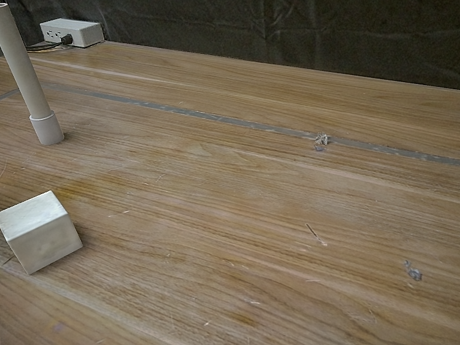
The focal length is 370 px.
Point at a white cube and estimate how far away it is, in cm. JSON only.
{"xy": [37, 241], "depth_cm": 36.0}
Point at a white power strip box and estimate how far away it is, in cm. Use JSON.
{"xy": [53, 28], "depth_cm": 93.0}
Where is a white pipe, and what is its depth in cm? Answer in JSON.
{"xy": [8, 42], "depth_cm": 47.6}
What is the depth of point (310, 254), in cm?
38.5
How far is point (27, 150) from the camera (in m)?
0.56
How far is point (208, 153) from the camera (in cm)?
54.1
